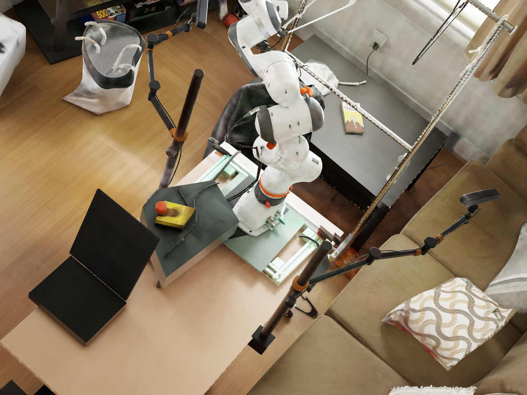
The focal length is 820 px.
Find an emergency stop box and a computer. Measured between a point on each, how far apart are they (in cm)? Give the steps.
Emergency stop box: at (167, 213), depth: about 285.6 cm
Computer: at (45, 310), depth: about 276.7 cm
Difference across the image: about 52.0 cm
Depth difference = 285.6 - 276.7 = 8.9 cm
Total distance = sqrt(difference across the image^2 + depth difference^2) = sqrt(52.0^2 + 8.9^2) = 52.8 cm
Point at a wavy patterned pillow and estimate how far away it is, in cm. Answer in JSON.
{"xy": [462, 320], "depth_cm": 323.9}
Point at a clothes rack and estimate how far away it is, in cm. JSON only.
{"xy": [394, 176], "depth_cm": 352.7}
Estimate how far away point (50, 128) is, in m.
4.02
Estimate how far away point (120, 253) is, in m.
2.73
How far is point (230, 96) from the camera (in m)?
4.40
